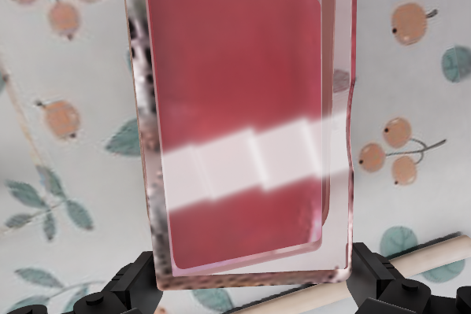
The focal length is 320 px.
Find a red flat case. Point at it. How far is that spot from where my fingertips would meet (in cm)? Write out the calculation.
Where the fingertips would meet: pixel (254, 262), depth ≈ 15.1 cm
Red flat case: pixel (218, 189), depth ≈ 12.8 cm
Forward = object depth - fingertip depth = 12.8 - 15.1 = -2.3 cm
Right of the fingertips ≈ -1.4 cm
Down from the fingertips ≈ -3.5 cm
Distance = √(forward² + right² + down²) = √((-2.3)² + (-1.4)² + (-3.5)²) = 4.4 cm
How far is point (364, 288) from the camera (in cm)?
12.1
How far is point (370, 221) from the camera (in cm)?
24.2
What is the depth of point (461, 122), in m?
0.227
